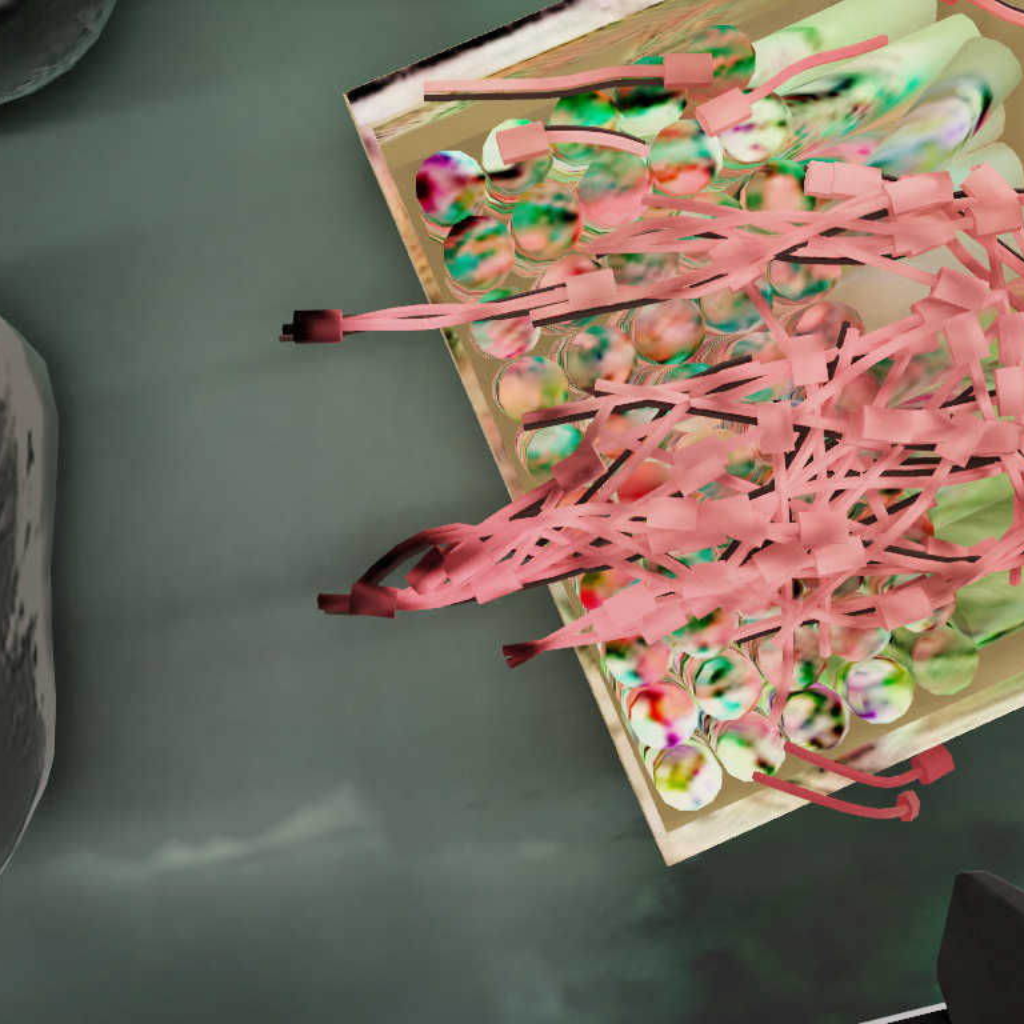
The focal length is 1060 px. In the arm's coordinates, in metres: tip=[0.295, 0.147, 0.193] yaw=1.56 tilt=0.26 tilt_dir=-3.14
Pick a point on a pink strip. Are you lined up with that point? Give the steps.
Pink strip: at (628, 618)
Going straight down, the gripper lands at: (455, 596)
Gap right in the image ≈ 0.032 m
Gap up in the image ≈ 0.011 m (measured parallel to the ground, though from here the point appears below the landing spot)
Image right, in the arm's axes = (cos(yaw), sin(yaw)) = (cos(1.56), sin(1.56)) = (0.011, 1.000)
Image up, in the arm's axes = (-sin(yaw), cos(yaw)) = (-1.000, 0.011)
Move = gap right × image right + gap up × image up = 0.032 × (0.011, 1.000) + 0.011 × (-1.000, 0.011) = (-0.011, 0.032) m
New position = tip + move = (0.295, 0.147) + (-0.011, 0.032) = (0.284, 0.179) m
Length of the move = √((-0.011)² + 0.032²) = 0.034 m
Lined up (within 0.02 m)? 0.034 ≥ 0.02, so no
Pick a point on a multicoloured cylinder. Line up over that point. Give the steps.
Multicoloured cylinder: at (940, 132)
Going straight down, the gripper lands at: (455, 596)
Gap right in the image ≈ 0.097 m
Gap up in the image ≈ 0.103 m
Image right, in the arm's axes = (cos(yaw), sin(yaw)) = (cos(1.56), sin(1.56)) = (0.011, 1.000)
Image up, in the arm's axes = (-sin(yaw), cos(yaw)) = (-1.000, 0.011)
Move = gap right × image right + gap up × image up = 0.097 × (0.011, 1.000) + 0.103 × (-1.000, 0.011) = (-0.102, 0.098) m
New position = tip + move = (0.295, 0.147) + (-0.102, 0.098) = (0.193, 0.245) m
Length of the move = √((-0.102)² + 0.098²) = 0.141 m
Lined up before moving (within 0.02 m)? 0.141 ≥ 0.02, so no
